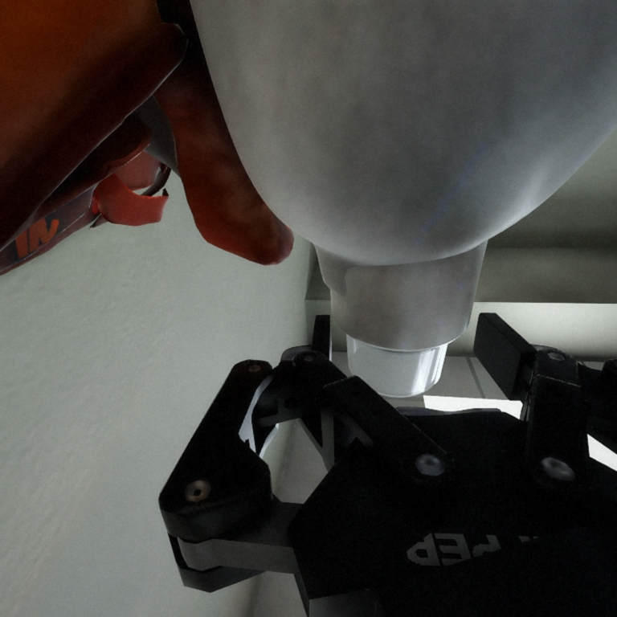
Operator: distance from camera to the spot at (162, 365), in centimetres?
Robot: 59.4 centimetres
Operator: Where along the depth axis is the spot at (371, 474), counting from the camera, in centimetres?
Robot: 7.9 centimetres
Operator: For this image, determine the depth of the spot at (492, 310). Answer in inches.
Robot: 74.1 inches
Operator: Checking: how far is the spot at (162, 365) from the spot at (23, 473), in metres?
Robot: 0.255 metres
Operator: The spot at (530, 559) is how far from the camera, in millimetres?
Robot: 40 millimetres
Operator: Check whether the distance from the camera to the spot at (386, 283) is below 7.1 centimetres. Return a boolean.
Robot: false
